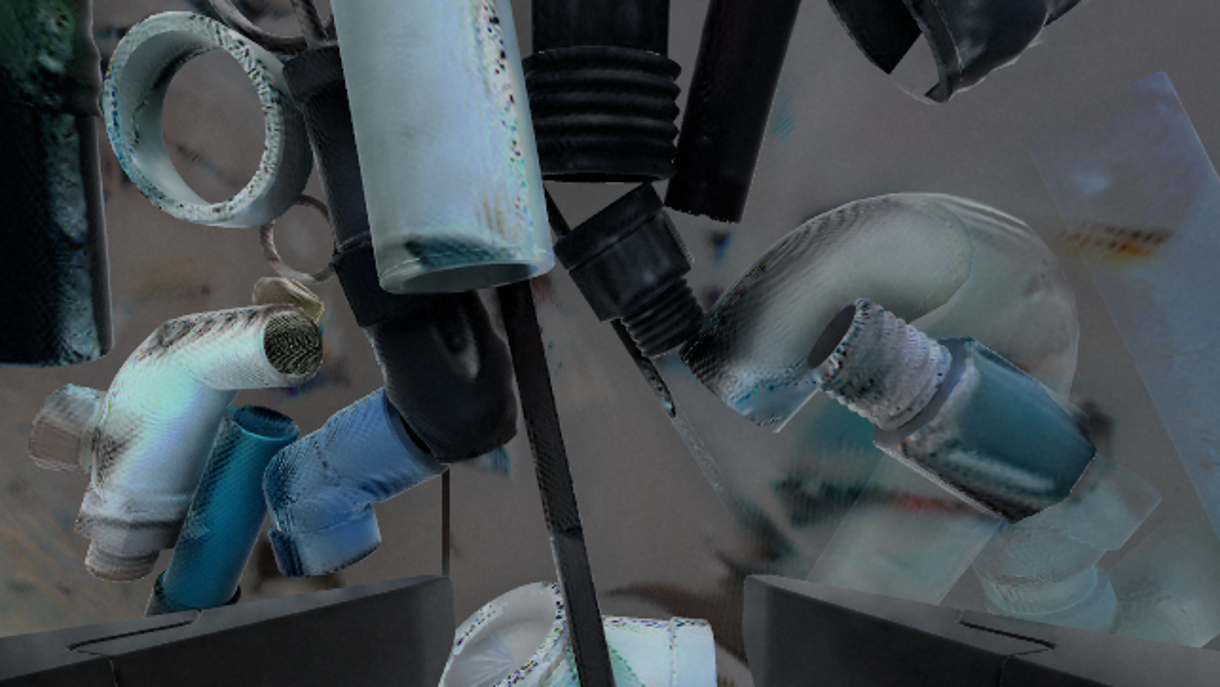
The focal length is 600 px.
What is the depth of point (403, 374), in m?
0.15
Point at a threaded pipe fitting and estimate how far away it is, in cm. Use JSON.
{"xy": [924, 418], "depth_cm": 11.6}
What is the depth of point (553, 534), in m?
0.16
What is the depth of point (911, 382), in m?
0.12
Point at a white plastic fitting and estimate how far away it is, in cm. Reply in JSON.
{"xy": [133, 488], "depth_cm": 16.9}
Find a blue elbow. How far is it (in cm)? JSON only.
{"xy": [355, 441], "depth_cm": 15.8}
